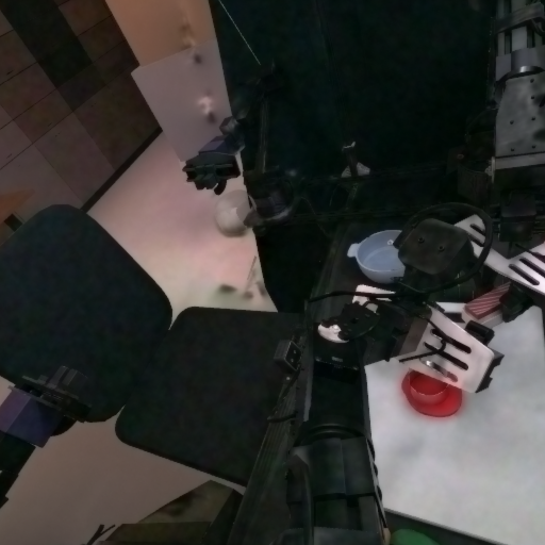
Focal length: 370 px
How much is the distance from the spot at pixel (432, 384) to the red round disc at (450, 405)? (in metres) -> 0.039 meters
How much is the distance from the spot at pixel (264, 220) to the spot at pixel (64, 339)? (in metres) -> 0.596 meters
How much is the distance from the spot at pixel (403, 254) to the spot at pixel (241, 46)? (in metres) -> 0.810 meters
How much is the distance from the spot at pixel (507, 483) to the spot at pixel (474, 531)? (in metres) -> 0.074 meters
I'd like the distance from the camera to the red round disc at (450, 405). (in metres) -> 0.546 meters
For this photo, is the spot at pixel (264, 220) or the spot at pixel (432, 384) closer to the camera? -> the spot at pixel (432, 384)
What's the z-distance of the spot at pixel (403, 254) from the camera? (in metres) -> 0.339 meters
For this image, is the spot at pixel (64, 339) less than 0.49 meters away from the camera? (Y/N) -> N
